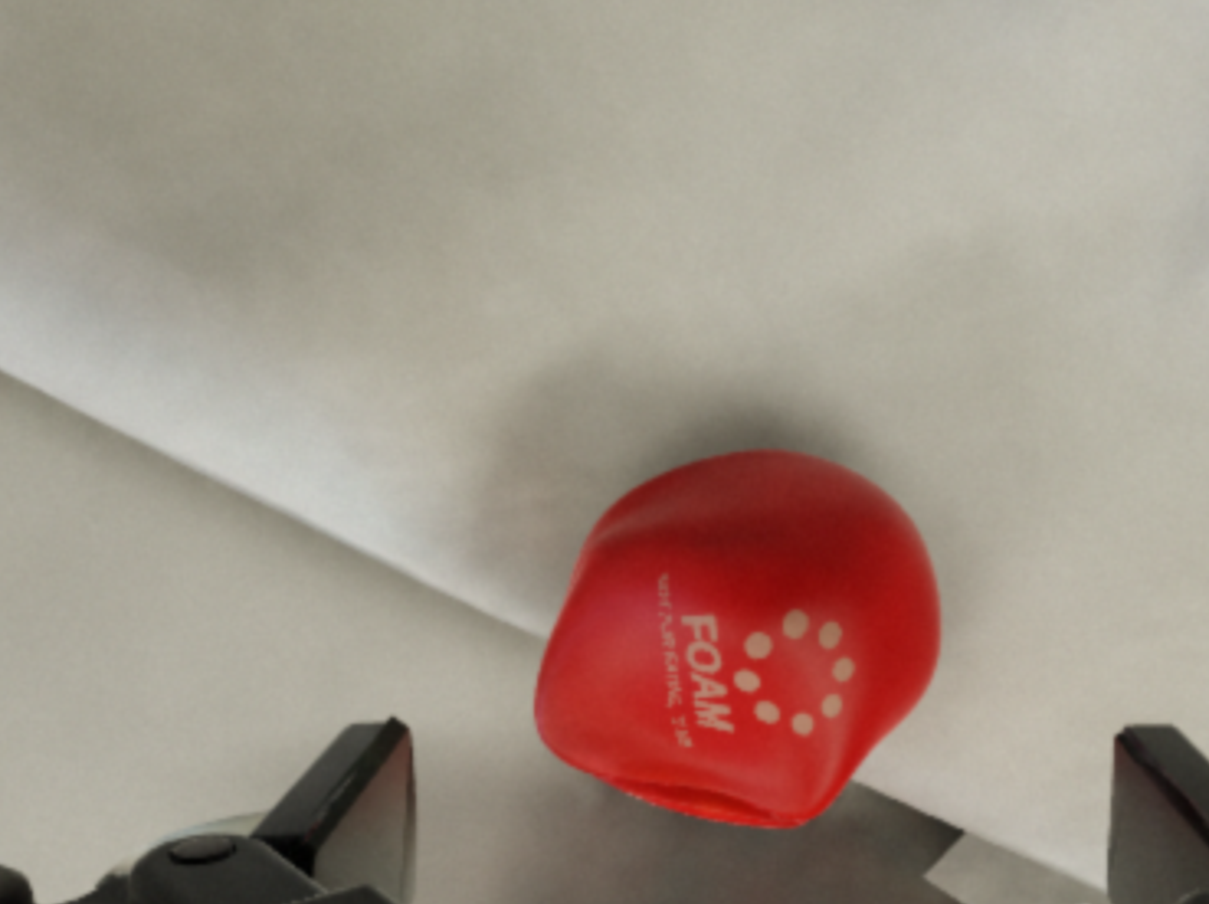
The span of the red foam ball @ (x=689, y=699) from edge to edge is 5.4 centimeters.
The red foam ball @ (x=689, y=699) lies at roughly 20.6 centimeters from the camera.
